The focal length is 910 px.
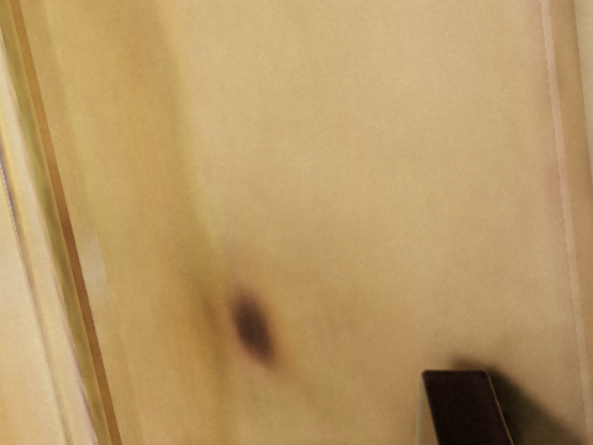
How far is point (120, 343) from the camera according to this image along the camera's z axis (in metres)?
0.18

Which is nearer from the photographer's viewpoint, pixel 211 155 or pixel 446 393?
pixel 446 393

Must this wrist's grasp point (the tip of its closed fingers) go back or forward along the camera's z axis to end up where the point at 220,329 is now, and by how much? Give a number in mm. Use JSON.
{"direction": "forward", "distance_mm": 35}

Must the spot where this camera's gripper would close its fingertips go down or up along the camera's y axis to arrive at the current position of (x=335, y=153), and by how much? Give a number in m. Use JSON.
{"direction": "up", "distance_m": 0.031}

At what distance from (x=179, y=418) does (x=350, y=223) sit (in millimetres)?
66

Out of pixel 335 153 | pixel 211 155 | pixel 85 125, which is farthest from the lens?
pixel 85 125

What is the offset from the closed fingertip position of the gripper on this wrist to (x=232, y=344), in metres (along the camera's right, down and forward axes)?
(0.005, -0.004, 0.033)

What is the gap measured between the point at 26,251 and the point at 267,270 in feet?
0.50

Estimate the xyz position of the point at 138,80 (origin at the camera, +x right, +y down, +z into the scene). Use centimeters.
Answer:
(-2.4, -2.2, 13.9)

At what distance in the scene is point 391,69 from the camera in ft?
0.32

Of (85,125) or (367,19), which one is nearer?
(367,19)

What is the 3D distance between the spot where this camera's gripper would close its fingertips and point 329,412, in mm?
27

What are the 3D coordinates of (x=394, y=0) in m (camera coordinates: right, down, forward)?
(0.010, -0.023, 0.095)

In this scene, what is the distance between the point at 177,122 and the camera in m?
0.13

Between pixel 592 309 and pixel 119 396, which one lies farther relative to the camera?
pixel 119 396

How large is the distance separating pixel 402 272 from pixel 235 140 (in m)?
0.03

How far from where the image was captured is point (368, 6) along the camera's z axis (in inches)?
3.85

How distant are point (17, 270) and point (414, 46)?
0.20 m

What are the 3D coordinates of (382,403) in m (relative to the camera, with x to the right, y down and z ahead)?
(0.011, 0.023, 0.115)

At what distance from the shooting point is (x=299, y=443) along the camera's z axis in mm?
132

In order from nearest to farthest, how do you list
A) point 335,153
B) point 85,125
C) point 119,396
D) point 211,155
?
point 335,153 < point 211,155 < point 85,125 < point 119,396

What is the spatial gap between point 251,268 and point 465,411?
0.05 m

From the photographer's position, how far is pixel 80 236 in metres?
0.18

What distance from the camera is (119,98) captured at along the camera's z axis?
0.475 ft

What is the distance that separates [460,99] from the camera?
0.09m

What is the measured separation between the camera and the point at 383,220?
105 mm
